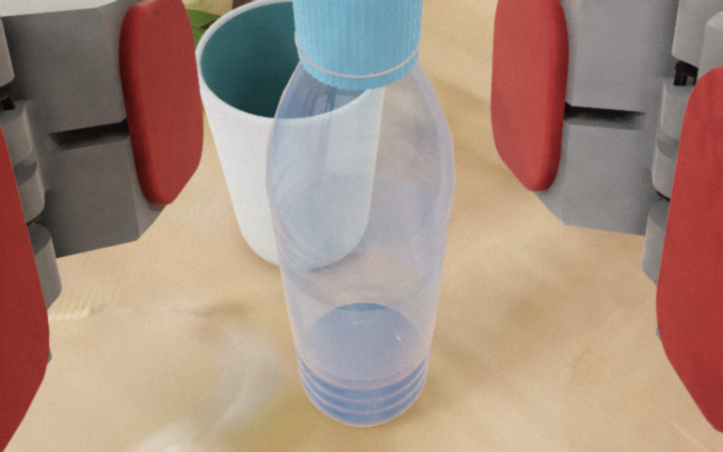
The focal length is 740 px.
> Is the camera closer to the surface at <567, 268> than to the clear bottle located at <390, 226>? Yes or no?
no
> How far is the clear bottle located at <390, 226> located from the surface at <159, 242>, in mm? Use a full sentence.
Taking depth into account, the clear bottle located at <390, 226> and the surface at <159, 242> are 219 millimetres apart.
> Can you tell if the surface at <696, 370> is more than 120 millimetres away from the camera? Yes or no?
no
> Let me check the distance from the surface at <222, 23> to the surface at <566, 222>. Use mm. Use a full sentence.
The segment joining the surface at <222, 23> and the surface at <566, 222> has a length of 245 millimetres.
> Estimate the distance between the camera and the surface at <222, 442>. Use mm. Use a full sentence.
Relative to the camera, the surface at <222, 442> sits at a depth of 331 millimetres.
